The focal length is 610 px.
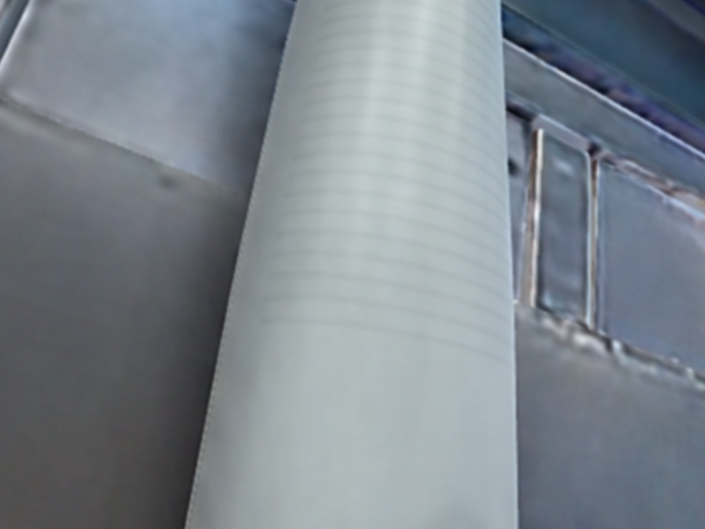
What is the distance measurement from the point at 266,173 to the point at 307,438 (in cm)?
5.2

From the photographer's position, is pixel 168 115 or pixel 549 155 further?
pixel 549 155

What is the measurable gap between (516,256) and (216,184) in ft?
0.314

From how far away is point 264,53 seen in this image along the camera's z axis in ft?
0.535

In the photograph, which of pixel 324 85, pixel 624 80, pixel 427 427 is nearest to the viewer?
pixel 427 427

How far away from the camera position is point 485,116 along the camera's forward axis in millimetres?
122

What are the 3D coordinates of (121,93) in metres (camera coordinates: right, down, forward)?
(-0.054, -0.040, 0.140)

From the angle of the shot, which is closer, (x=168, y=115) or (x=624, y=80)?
(x=168, y=115)

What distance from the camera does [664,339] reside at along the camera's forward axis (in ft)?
0.694

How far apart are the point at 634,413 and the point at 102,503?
0.493ft

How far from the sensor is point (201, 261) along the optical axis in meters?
0.132

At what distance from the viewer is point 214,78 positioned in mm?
153

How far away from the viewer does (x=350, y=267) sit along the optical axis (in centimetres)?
10.0

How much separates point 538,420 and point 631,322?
6.2 cm

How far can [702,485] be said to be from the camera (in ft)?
0.626

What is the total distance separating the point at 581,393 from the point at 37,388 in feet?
0.462

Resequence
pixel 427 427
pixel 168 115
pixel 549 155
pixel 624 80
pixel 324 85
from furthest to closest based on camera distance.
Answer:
pixel 624 80 → pixel 549 155 → pixel 168 115 → pixel 324 85 → pixel 427 427

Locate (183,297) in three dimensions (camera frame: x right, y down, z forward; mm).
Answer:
(-36, 7, 127)

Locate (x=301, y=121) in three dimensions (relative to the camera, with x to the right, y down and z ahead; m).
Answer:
(-0.010, -0.027, 0.115)

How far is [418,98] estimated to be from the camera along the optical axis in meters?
0.115

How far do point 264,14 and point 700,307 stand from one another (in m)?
0.180

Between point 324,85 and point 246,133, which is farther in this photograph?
point 246,133

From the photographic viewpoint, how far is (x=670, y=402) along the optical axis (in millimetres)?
195
